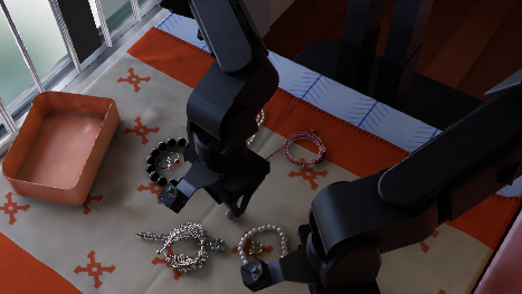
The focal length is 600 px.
How wide is the orange-pink tray at 44,167? Use millimetres. Number only.
141
How much distance lies between the black bead bracelet at 170,143 and the orange-pink tray at 44,167, point to point? Use millimetres. Number only.
205
